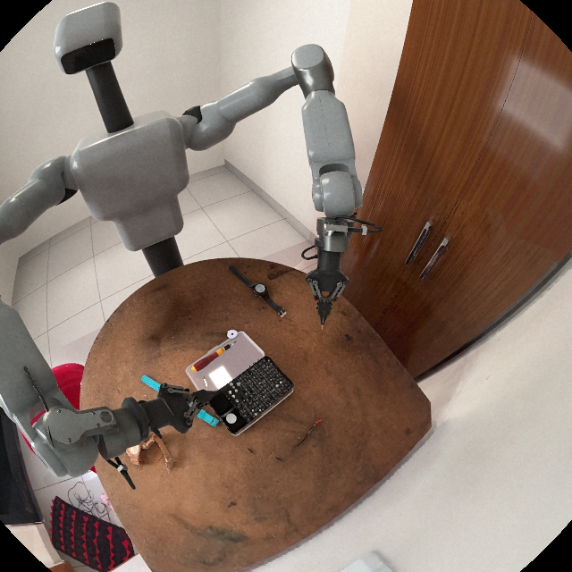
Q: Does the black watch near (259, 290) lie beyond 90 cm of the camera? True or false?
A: False
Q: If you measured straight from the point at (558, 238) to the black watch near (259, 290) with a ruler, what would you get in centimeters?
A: Around 85.3 cm
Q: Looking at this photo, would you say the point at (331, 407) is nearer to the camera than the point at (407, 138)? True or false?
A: True
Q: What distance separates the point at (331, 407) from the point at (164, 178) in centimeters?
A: Around 68.8 cm
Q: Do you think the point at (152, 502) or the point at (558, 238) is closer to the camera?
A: The point at (152, 502)
